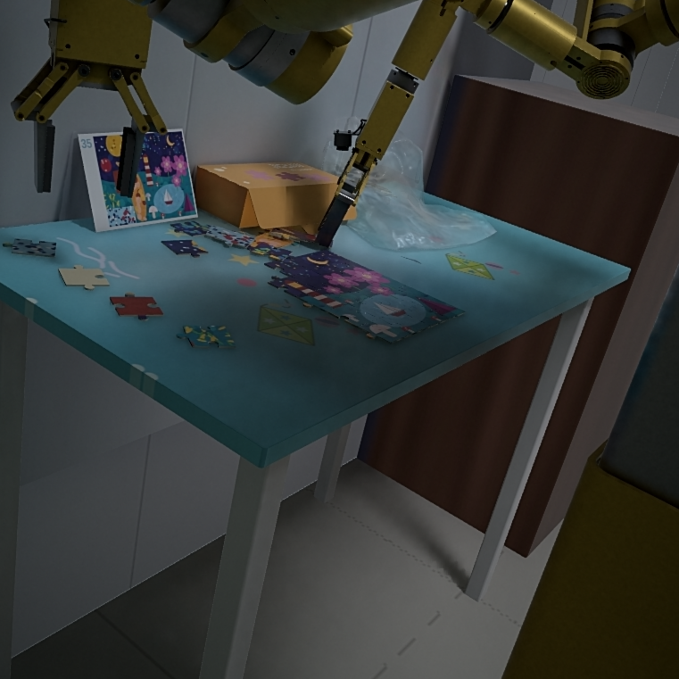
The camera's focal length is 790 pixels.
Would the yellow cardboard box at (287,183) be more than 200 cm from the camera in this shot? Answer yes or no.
No.
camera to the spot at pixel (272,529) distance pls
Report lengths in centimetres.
Roughly 76.8 cm.
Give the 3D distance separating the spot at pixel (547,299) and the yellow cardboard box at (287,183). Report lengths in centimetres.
Roughly 41.6 cm.
